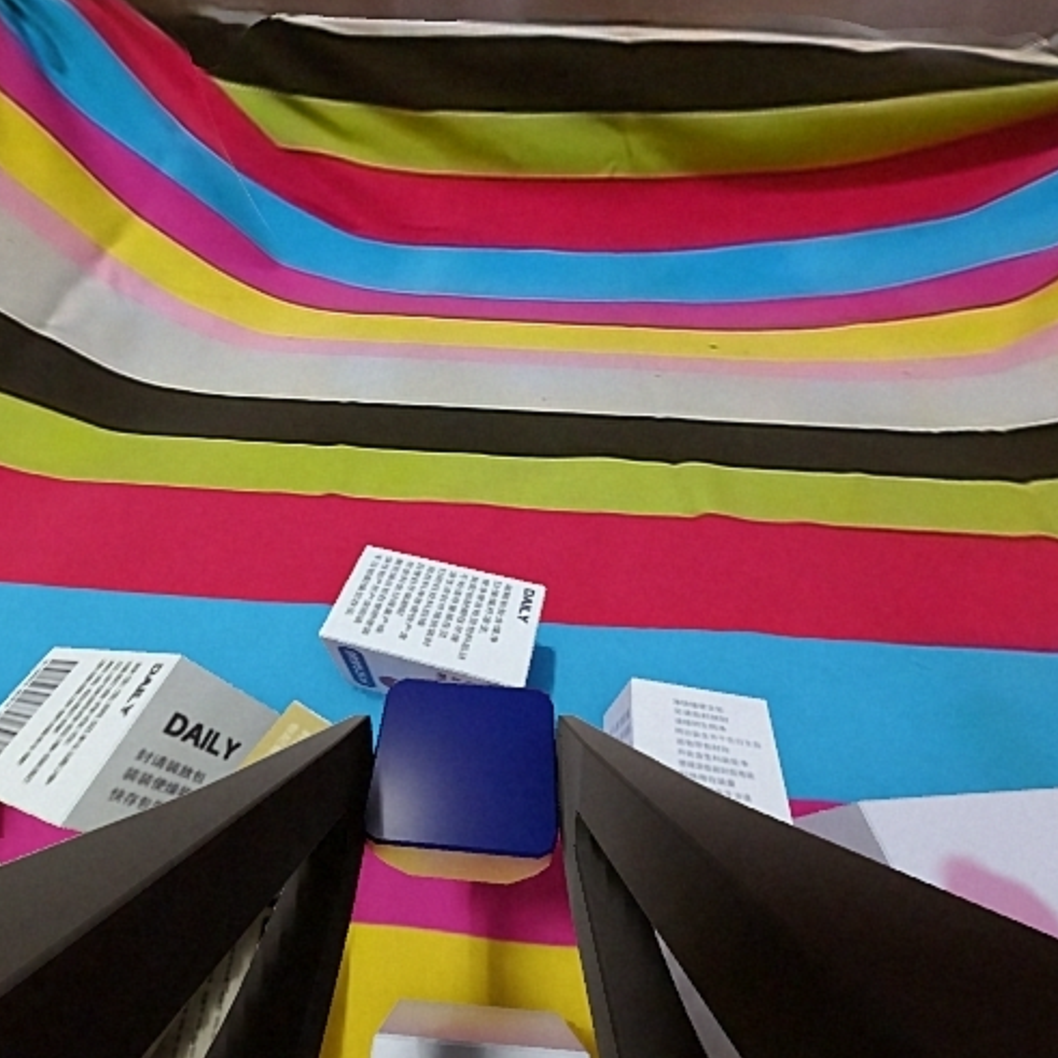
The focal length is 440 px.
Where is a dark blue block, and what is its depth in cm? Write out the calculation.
Position in the image: (488, 774)
Opposite edges: (370, 773), (557, 789)
Span in the image = √((557 - 370)² + (789 - 773)²) = 188 px
Actual span ≈ 2.7 cm
Distance = focal length · actual span / span in the image = 440 · 2.7 / 188 = 6.3 cm
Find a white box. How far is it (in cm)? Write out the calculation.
Position in the image: (382, 641)
Opposite edges: (331, 609), (529, 654)
Span in the image = √((529 - 331)² + (654 - 609)²) = 203 px
Actual span ≈ 6.7 cm
Distance = focal length · actual span / span in the image = 440 · 6.7 / 203 = 14.5 cm
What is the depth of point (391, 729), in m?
0.067
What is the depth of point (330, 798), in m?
0.051
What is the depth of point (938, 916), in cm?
2.2
